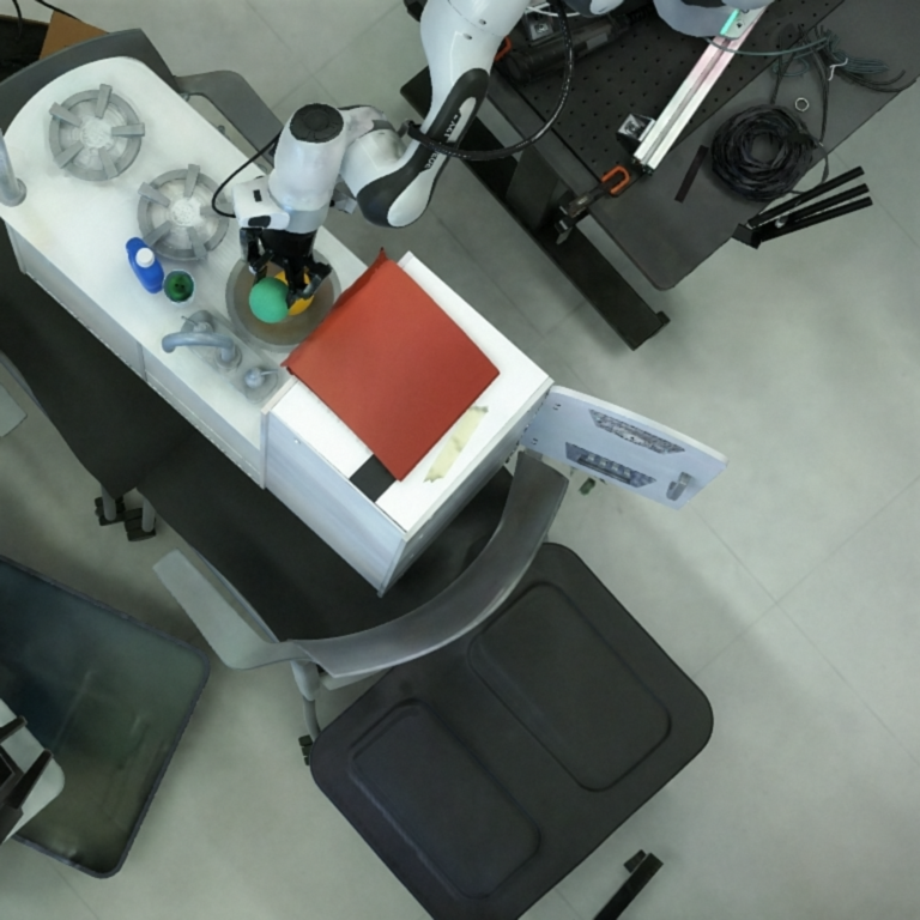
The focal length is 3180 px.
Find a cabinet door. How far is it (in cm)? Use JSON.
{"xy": [628, 442], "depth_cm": 427.6}
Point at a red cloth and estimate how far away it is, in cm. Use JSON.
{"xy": [379, 386], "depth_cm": 413.8}
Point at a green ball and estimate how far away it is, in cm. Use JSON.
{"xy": [268, 296], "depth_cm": 445.1}
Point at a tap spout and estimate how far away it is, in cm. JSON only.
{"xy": [188, 337], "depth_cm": 435.6}
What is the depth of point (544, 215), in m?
5.294
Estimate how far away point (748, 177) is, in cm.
472.3
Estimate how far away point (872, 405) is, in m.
5.479
